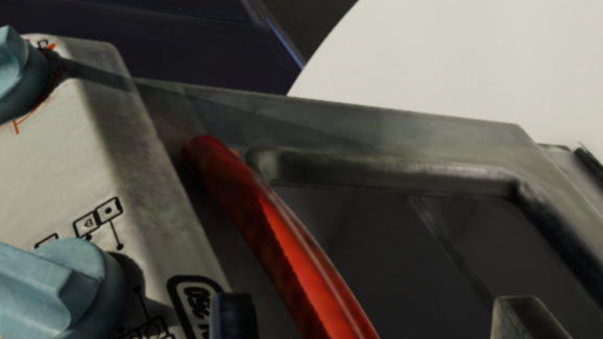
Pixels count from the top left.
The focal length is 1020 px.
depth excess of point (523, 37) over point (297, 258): 302 millimetres.
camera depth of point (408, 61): 745 millimetres.
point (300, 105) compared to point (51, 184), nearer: Point (51, 184).
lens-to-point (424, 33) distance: 731 millimetres.
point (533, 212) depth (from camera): 511 millimetres.
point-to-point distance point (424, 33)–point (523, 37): 100 millimetres.
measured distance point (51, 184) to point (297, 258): 89 millimetres.
